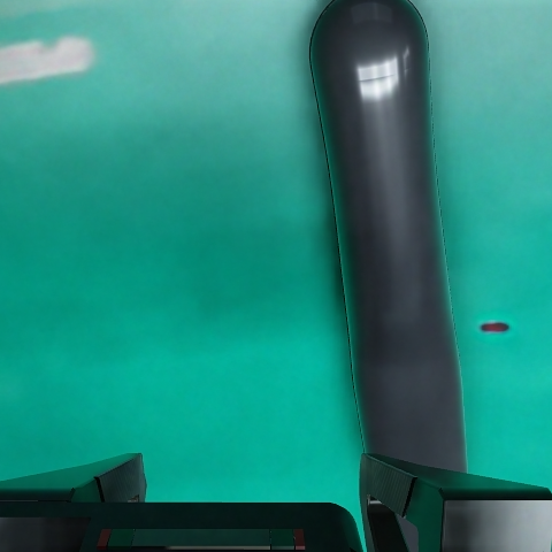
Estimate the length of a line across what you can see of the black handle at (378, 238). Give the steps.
Real size ≈ 3.2 cm
Edges: (337, 243), (443, 232)
Apparent size = √((443 - 337)² + (243 - 232)²) = 107 px
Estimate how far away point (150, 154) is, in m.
0.236
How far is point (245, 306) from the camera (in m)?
0.267
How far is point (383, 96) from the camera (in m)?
0.203
